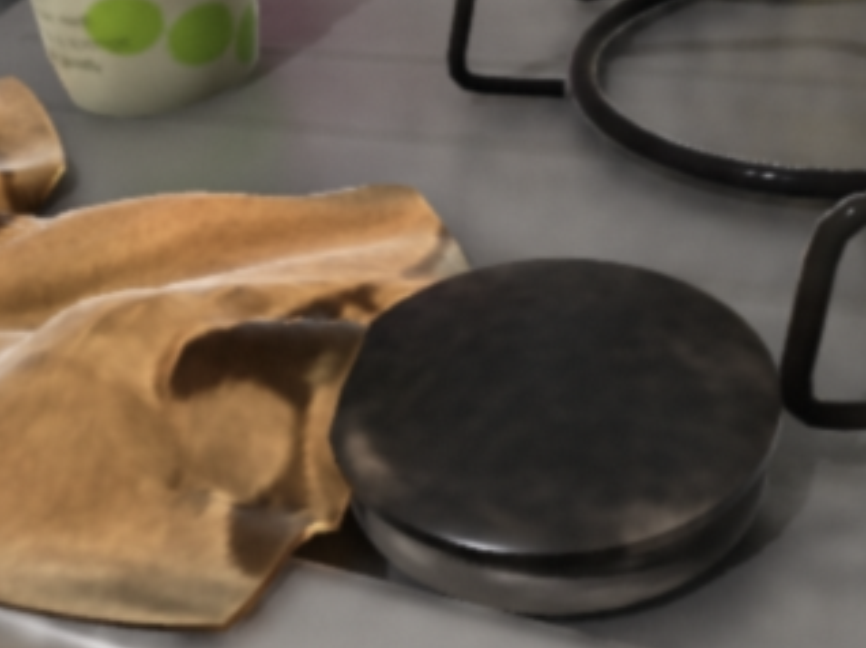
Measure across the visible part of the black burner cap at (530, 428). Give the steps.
Physical span: about 7.2 cm
Edge pixels: (343, 384), (764, 484)
Apparent span = sqrt((764 - 343)^2 + (484 - 384)^2) = 433 px
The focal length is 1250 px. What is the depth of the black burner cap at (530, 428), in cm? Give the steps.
Distance from the camera = focal length * physical span / apparent span = 1250 * 7.2 / 433 = 20.8 cm
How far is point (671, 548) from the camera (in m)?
0.20
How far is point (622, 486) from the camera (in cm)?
19.3
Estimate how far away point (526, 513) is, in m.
0.19
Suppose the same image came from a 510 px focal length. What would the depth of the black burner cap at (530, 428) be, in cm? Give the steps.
Distance from the camera = focal length * physical span / apparent span = 510 * 7.2 / 433 = 8.5 cm
